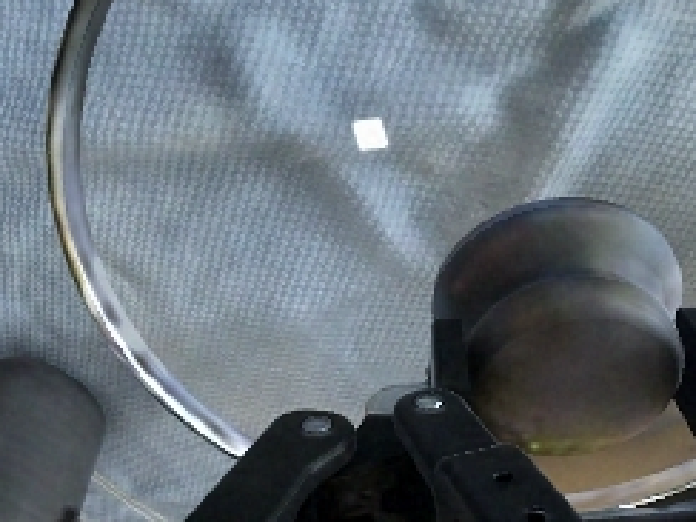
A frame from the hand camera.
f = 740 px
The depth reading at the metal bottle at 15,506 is 33 cm.
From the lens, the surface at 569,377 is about 15 cm away.
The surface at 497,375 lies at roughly 15 cm from the camera.
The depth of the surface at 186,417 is 24 cm.
